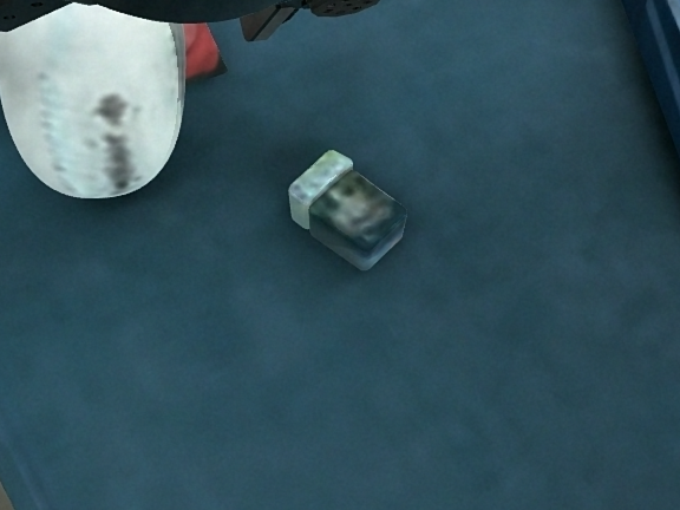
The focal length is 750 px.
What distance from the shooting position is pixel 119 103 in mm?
250

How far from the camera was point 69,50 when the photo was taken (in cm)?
23.3

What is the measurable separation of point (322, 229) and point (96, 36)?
102 millimetres

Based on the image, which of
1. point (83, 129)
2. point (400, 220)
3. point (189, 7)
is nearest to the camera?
point (189, 7)

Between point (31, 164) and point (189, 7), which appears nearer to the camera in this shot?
point (189, 7)

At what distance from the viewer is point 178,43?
0.255m

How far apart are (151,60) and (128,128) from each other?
0.085 ft

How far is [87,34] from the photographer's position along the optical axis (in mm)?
232

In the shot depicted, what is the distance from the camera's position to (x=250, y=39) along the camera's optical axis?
0.822 feet

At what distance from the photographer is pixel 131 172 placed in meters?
0.276

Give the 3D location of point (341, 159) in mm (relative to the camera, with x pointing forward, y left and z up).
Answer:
(281, -1, 36)

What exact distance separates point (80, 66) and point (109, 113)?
0.76 inches

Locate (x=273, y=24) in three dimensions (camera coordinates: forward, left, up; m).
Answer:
(0.238, 0.021, 0.073)

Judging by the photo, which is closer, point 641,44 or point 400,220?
point 400,220

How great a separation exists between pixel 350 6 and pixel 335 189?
7.74 inches

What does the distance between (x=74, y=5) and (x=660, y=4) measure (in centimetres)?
22.3

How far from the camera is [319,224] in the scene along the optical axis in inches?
11.01

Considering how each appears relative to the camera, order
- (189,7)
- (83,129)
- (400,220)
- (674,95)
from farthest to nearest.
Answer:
(674,95) > (400,220) > (83,129) > (189,7)

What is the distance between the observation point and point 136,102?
0.252 m

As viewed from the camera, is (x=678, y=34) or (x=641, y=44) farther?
(x=641, y=44)

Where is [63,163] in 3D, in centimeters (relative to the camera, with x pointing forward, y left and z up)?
(26.3, 9.7, 3.2)

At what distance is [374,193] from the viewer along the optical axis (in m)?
0.278

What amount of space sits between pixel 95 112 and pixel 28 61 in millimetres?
25
